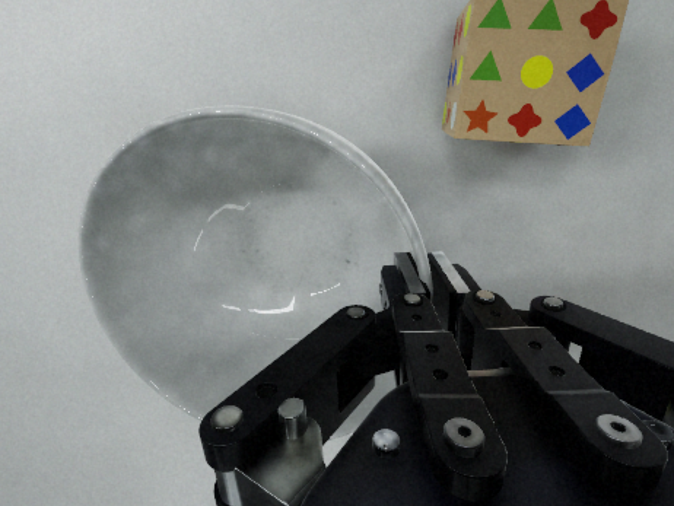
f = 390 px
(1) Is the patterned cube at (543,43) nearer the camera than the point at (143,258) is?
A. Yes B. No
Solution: A. Yes
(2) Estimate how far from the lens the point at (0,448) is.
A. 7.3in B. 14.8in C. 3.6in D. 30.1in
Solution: B. 14.8in
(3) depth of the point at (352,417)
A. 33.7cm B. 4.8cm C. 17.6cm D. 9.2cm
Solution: C. 17.6cm
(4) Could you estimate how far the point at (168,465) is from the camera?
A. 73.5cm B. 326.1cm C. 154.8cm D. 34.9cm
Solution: D. 34.9cm
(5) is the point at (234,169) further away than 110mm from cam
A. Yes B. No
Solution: A. Yes
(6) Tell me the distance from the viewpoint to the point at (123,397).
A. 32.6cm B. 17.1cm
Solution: A. 32.6cm
